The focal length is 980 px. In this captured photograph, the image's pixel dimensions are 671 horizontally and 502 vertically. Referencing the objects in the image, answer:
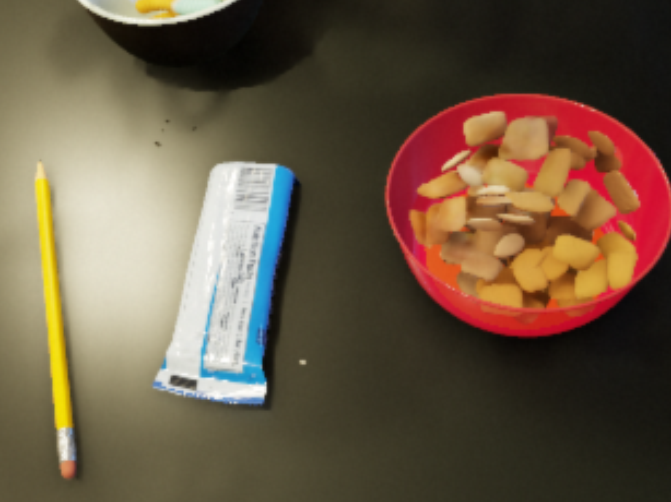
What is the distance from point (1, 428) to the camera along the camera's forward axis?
43.3 centimetres

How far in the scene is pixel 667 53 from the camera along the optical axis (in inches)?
21.52

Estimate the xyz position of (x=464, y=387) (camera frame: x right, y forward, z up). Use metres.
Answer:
(0.055, 0.437, -0.059)

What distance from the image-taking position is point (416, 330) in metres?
0.454

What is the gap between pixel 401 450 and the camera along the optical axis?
1.380 ft

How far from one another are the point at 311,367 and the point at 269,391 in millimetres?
22

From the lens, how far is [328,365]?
1.461 feet

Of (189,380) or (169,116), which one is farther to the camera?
(169,116)

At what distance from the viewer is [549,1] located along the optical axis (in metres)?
0.576

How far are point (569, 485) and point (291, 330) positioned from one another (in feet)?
0.445

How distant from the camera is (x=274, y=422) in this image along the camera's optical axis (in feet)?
1.411

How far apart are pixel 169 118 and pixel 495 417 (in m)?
0.242

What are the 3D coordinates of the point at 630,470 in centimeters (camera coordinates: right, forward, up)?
(11.8, 41.3, -8.8)

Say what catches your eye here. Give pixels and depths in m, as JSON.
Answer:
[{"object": "yellow pencil", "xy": [57, 387], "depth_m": 0.436}, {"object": "blue white packet", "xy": [217, 328], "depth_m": 0.442}]

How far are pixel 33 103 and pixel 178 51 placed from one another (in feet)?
0.327

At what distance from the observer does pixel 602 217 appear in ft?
1.466
